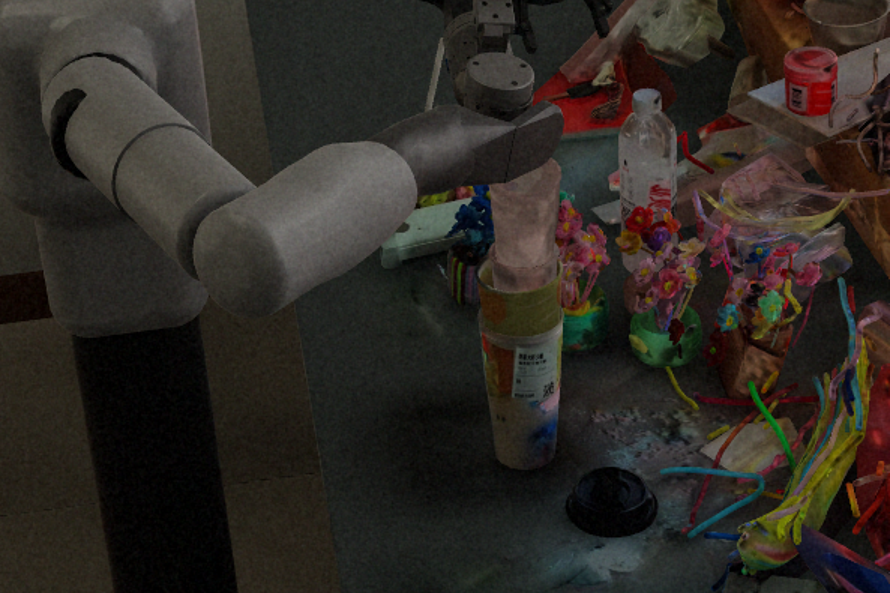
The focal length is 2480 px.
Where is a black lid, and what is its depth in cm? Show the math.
Pixel: (599, 497)
Opposite edges: (565, 502), (657, 502)
Size in the image = 657 - 565 = 92 px
Physical size ≈ 8.8 cm
Depth = focal length · physical size / size in the image = 2480 · 8.8 / 92 = 237.2 cm
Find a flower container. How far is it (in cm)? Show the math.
Pixel: (731, 350)
Opposite edges: (745, 399), (756, 246)
Size in the image = √((756 - 745)² + (399 - 246)²) = 153 px
Physical size ≈ 15.7 cm
Depth = focal length · physical size / size in the image = 2480 · 15.7 / 153 = 254.5 cm
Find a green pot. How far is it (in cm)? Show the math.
Pixel: (647, 337)
Opposite edges: (664, 367), (668, 243)
Size in the image = √((668 - 664)² + (367 - 243)²) = 124 px
Physical size ≈ 13.1 cm
Depth = focal length · physical size / size in the image = 2480 · 13.1 / 124 = 262.0 cm
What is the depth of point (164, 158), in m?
1.923
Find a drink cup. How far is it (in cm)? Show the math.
Pixel: (521, 359)
Opposite edges: (486, 388), (559, 388)
Size in the image = 559 - 486 = 73 px
Physical size ≈ 7.1 cm
Depth = focal length · physical size / size in the image = 2480 · 7.1 / 73 = 241.2 cm
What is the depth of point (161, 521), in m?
2.500
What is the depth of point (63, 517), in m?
3.720
